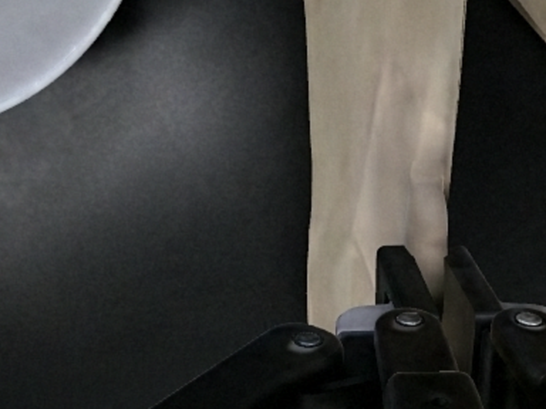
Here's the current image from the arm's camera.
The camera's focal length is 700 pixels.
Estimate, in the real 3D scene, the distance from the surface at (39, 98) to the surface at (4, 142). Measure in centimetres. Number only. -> 2.4
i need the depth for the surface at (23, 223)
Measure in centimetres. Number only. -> 29.7
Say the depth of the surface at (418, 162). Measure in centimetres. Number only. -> 16.4
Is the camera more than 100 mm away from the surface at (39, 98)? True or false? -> True.
